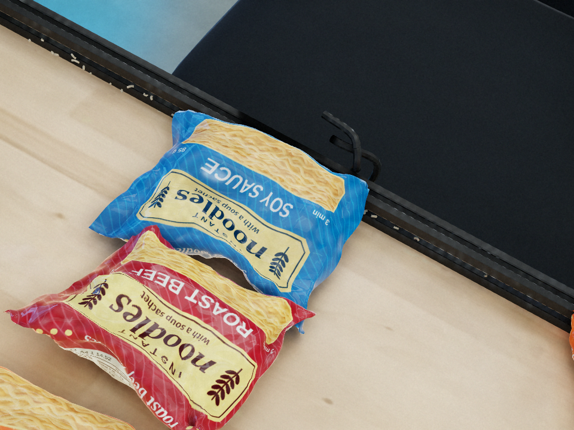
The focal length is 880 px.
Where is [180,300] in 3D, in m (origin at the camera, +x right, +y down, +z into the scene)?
(-0.057, 0.046, 0.469)

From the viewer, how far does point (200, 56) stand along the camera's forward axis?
39.88 inches

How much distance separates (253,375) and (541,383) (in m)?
0.194

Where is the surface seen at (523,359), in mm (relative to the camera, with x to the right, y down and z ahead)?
(149, 91, 549)

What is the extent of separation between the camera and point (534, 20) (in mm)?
1213

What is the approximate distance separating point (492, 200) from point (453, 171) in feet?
0.174

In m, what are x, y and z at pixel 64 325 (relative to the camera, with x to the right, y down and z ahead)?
(-0.110, 0.055, 0.437)

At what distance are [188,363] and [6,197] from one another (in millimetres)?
183

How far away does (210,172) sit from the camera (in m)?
0.548

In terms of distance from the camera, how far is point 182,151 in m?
0.554

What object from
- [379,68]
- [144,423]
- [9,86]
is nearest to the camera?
[144,423]

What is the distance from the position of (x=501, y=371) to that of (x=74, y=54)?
0.372 meters

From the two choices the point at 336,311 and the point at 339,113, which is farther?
the point at 339,113

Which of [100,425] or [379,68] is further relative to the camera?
[379,68]

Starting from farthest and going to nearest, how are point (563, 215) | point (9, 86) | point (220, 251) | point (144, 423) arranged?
point (563, 215)
point (9, 86)
point (220, 251)
point (144, 423)

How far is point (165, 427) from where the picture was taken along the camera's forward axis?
0.464m

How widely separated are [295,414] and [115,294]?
120 mm

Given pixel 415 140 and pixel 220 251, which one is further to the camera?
pixel 415 140

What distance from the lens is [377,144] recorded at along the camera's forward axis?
3.118 ft

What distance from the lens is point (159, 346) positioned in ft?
1.443

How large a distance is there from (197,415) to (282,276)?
12.5 centimetres

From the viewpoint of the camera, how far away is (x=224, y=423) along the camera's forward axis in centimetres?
43.5

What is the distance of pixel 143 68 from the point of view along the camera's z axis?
629 millimetres
